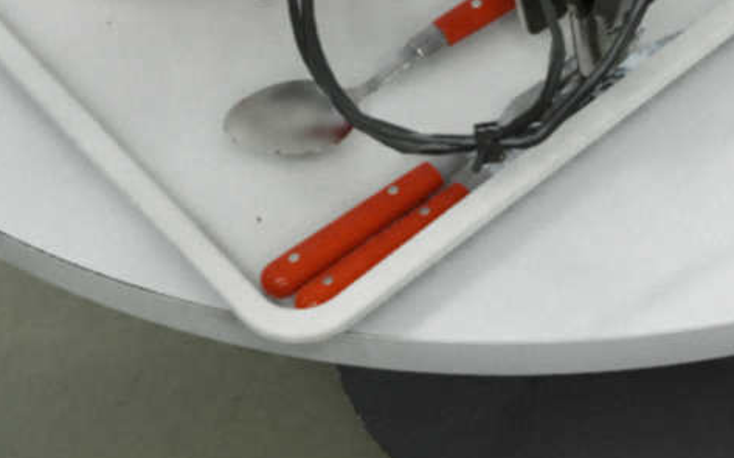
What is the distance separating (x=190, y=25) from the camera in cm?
99.5

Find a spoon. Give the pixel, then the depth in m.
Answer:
(287, 109), 0.955 m

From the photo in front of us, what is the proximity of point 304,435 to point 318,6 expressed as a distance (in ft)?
2.475

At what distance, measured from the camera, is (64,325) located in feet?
5.841

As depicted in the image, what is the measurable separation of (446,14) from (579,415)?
2.438 feet

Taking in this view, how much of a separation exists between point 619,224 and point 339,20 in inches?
6.33

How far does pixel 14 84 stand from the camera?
0.995 m

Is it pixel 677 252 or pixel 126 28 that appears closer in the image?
pixel 677 252

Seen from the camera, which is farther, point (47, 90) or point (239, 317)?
point (47, 90)

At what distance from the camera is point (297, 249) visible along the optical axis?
2.986 feet

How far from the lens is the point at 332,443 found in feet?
5.564

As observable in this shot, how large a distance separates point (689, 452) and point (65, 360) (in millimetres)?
489

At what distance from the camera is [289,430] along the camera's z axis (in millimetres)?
1706

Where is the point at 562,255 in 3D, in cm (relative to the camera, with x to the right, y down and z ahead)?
(7.9, 1.1, 91.4)

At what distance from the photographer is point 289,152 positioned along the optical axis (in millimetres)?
930

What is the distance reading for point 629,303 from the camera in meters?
0.898

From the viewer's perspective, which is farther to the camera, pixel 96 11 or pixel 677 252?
pixel 96 11

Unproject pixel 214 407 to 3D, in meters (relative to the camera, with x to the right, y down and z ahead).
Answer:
(-0.116, 0.136, 1.724)
